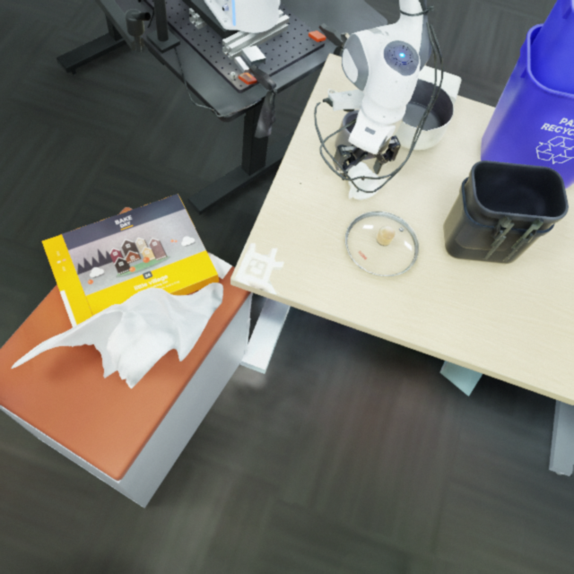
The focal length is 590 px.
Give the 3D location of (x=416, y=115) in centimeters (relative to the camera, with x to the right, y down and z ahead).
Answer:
(33.2, -44.0, 151.4)

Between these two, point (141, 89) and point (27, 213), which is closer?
point (27, 213)

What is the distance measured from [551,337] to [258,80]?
929 millimetres

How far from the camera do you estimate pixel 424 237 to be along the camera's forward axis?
4.449 ft

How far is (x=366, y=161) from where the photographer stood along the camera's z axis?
4.710 ft

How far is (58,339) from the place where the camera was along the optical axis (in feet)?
3.792

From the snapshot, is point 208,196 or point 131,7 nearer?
point 131,7

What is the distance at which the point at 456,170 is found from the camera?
1.452m

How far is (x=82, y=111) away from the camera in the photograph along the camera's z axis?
2.349m

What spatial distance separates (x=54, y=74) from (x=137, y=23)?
5.589 ft

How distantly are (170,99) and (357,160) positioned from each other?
1.387m

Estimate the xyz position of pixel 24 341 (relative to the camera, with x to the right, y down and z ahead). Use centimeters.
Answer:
(-59.5, 12.3, 134.1)

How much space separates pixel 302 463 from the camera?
1.834 metres

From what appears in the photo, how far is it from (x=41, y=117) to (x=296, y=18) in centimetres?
119.3

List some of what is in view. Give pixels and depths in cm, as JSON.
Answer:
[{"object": "white plastic bag", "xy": [153, 333], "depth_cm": 109.9}, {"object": "black waste bin", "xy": [459, 217], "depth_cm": 123.5}, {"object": "glass saucepan lid", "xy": [372, 242], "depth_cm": 130.1}]

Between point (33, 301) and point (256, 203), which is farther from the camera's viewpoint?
point (256, 203)

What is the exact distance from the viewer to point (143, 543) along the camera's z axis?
168.8 cm

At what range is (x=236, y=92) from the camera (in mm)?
1524
